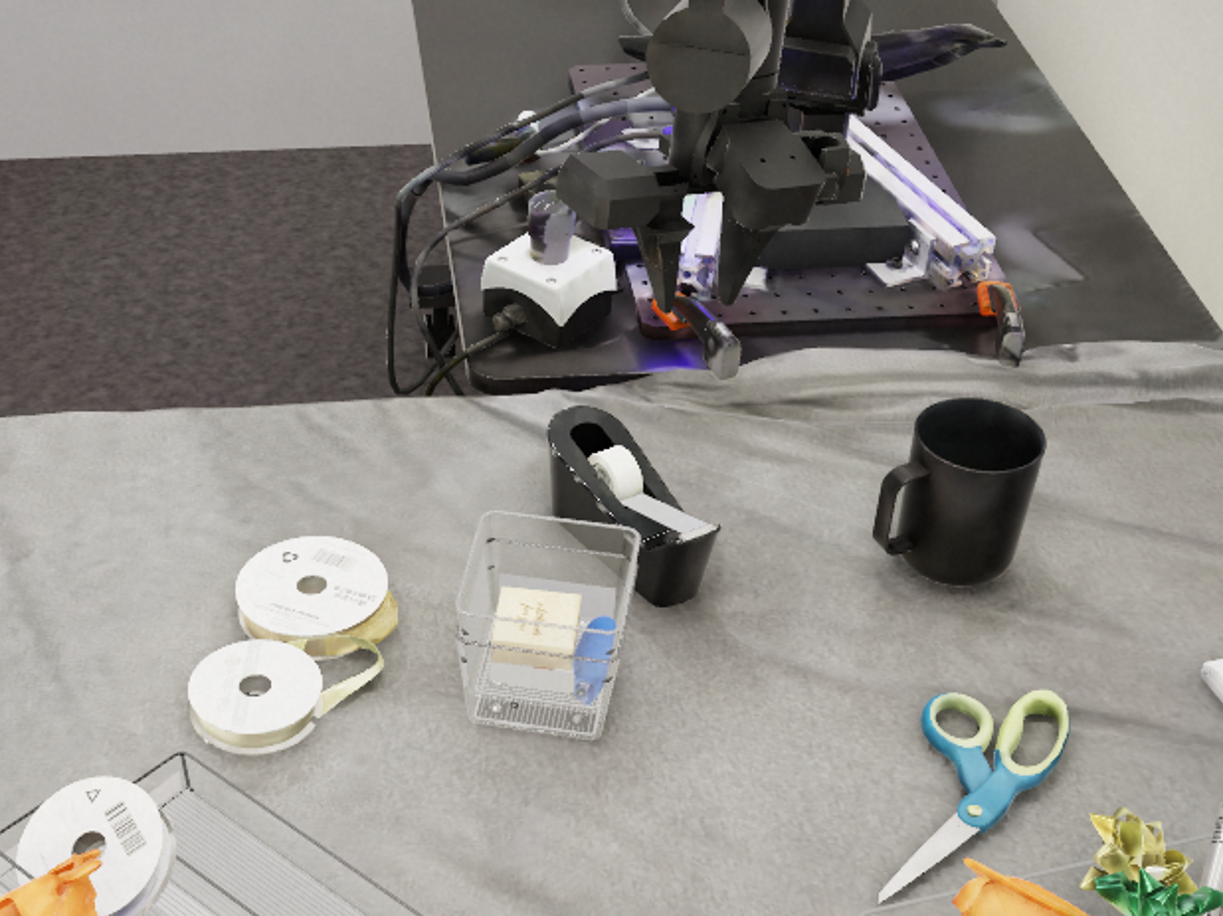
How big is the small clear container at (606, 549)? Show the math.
True size: about 10.6 cm
Edges: (463, 572), (629, 595)
Size in the image = sqrt((629 - 463)^2 + (595 - 572)^2) = 168 px
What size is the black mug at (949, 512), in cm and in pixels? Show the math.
True size: about 12.5 cm
Edges: (930, 579), (983, 397)
Size in the image = sqrt((983 - 930)^2 + (579 - 397)^2) = 190 px
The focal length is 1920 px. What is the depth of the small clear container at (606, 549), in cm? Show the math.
Depth = focal length * true size / size in the image = 1920 * 10.6 / 168 = 121.1 cm
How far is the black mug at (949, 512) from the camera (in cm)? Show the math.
Depth = focal length * true size / size in the image = 1920 * 12.5 / 190 = 126.3 cm
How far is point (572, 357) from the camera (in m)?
1.488
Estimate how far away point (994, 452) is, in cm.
128.4
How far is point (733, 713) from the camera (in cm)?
119.4
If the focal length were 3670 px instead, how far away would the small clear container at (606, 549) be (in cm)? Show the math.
Depth = focal length * true size / size in the image = 3670 * 10.6 / 168 = 231.6 cm
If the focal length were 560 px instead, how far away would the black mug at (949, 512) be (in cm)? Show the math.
Depth = focal length * true size / size in the image = 560 * 12.5 / 190 = 36.8 cm
